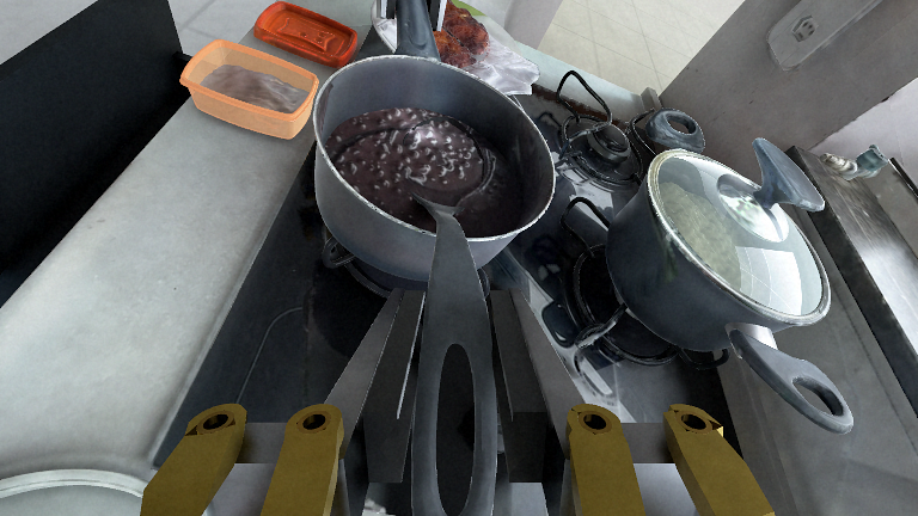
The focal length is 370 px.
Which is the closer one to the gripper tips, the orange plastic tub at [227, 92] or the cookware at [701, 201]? cookware
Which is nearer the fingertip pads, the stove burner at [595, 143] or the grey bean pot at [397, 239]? grey bean pot
